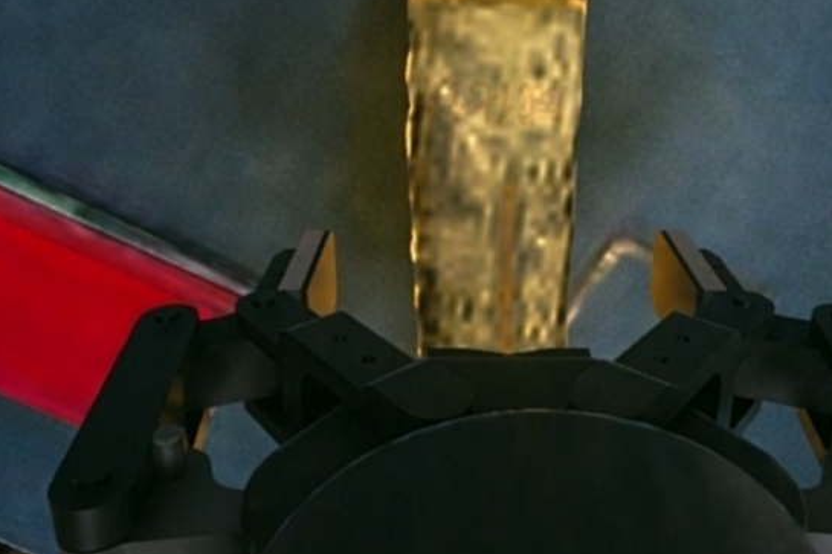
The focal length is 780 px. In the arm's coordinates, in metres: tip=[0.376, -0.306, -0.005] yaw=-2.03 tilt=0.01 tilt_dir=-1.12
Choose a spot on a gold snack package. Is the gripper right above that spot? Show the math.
Gold snack package: at (477, 148)
Spot straight below the gripper: (491, 241)
Offset right in the picture ≈ -0.003 m
Offset up in the picture ≈ 0.027 m
Picture right, in the arm's axes = (cos(yaw), sin(yaw)) = (cos(-2.03), sin(-2.03)) = (-0.443, -0.896)
Picture up, in the arm's axes = (-sin(yaw), cos(yaw)) = (0.896, -0.443)
Move = offset right × picture right + offset up × picture up = -0.003 × (-0.443, -0.896) + 0.027 × (0.896, -0.443) = (0.026, -0.009) m
Target = tip + move = (0.376, -0.306) + (0.026, -0.009) = (0.402, -0.315) m
Distance to move = √(0.026² + (-0.009)²) = 0.028 m
Lined up (within 0.02 m)? 0.028 ≥ 0.02, so no
